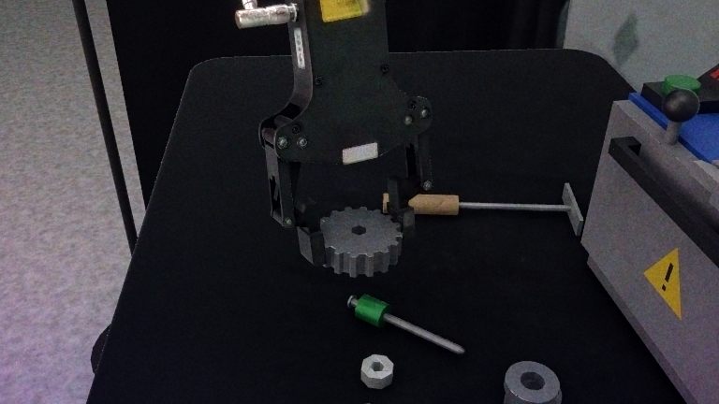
Taking depth into account, pixel 238,192 and the rod located at 375,316 are 239 mm apart.
Looking at the ring located at 520,372 and pixel 238,192, the one further back is pixel 238,192.
Pixel 149,196 appears at a camera distance of 1411 mm.
From the viewpoint of this photo, the large gear located at 359,251 is 357 mm away.
In this photo, of the spacer located at 374,367 and pixel 486,151, the more distant one is pixel 486,151.
The distance from the camera to pixel 598,239 minus the distance to pixel 330,45 comes out to 217 mm.
